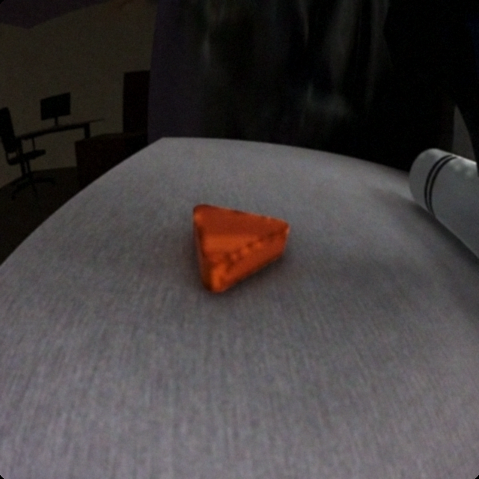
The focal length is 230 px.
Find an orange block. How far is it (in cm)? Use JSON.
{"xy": [221, 256], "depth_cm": 6.7}
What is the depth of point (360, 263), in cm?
9.6
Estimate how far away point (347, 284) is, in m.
0.083
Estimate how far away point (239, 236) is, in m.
0.078
